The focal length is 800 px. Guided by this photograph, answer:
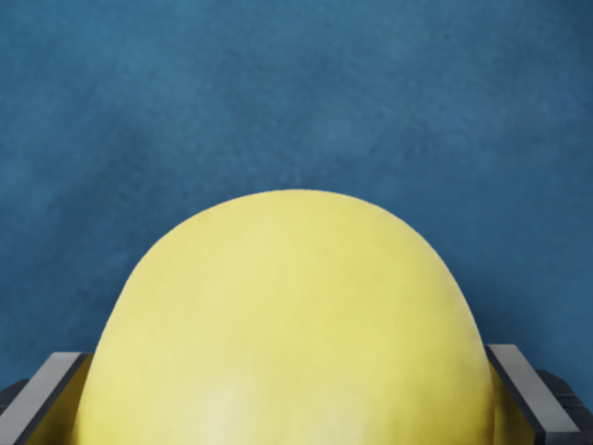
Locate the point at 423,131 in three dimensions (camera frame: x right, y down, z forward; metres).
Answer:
(0.037, -0.026, 0.229)

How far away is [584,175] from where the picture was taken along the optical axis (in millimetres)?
227

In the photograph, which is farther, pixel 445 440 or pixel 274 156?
pixel 274 156

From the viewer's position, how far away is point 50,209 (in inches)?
8.82

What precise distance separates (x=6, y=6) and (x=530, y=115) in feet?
0.51

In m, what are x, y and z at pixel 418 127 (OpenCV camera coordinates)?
(0.035, -0.027, 0.229)

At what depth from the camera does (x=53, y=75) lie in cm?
23.2

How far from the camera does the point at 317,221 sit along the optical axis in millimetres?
125

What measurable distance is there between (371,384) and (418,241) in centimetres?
3.3

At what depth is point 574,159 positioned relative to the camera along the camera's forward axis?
228 millimetres

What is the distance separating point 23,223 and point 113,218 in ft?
0.08

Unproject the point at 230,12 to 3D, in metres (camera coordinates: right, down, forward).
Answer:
(-0.019, -0.062, 0.236)

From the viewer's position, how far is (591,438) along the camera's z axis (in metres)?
0.10

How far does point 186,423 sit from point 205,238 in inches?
1.21

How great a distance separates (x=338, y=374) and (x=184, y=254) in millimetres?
33

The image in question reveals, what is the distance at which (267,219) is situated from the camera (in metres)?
0.12

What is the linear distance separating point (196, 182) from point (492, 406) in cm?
12.1

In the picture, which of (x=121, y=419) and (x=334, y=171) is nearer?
(x=121, y=419)

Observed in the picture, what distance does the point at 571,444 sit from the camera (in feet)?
0.35

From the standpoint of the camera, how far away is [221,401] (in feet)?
0.35
